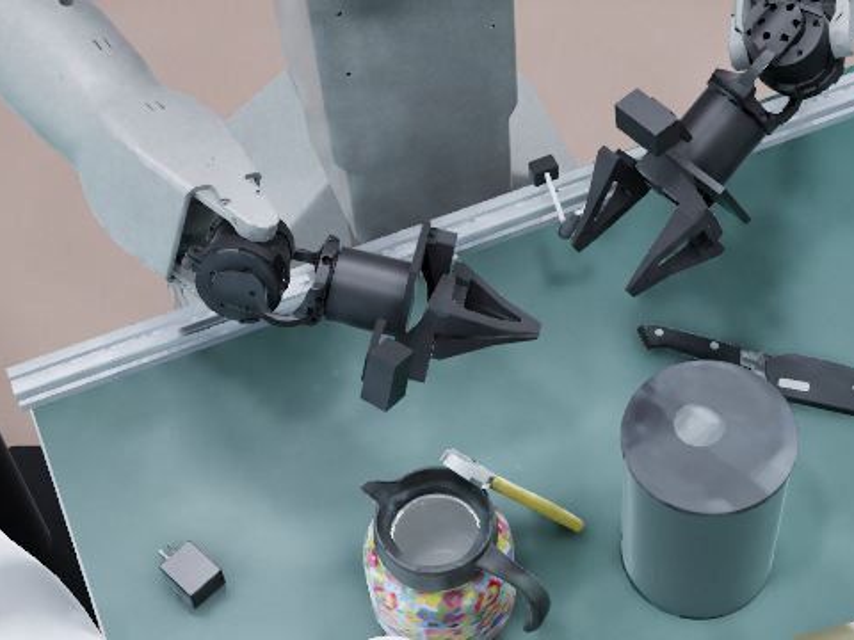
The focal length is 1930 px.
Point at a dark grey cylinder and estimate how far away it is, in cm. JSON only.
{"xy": [725, 553], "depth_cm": 143.0}
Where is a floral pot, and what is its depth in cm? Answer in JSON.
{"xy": [417, 557], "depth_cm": 154.8}
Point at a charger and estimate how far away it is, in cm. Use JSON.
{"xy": [201, 578], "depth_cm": 152.7}
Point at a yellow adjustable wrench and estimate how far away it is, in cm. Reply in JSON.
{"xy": [534, 502], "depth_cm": 149.8}
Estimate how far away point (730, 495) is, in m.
1.379
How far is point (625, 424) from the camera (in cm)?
141.4
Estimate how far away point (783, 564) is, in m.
1.552
